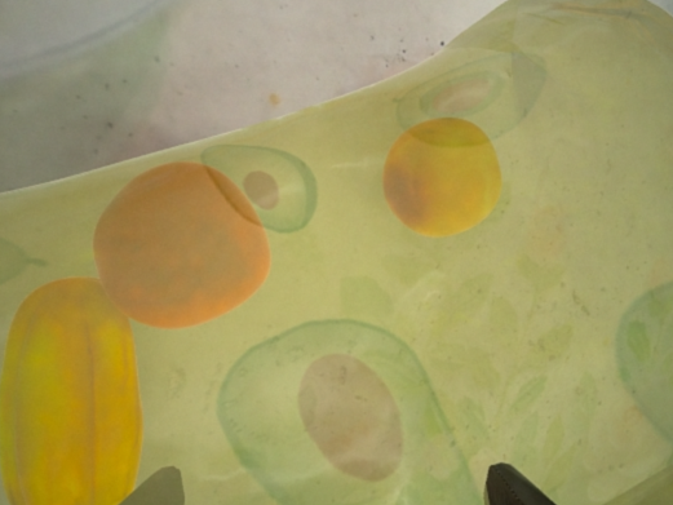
Q: Say how far pixel <176, 120> is from pixel <202, 97>. Measure in cm. Round it. Number only.
A: 2
Q: How much farther than pixel <7, 123> is pixel <345, 58> from the camera? Measure in cm. Round it. Number only.
A: 5
Q: How far away does pixel <89, 160> sit from the point where this was shot? Measure in cm. Round it. Number only.
A: 17
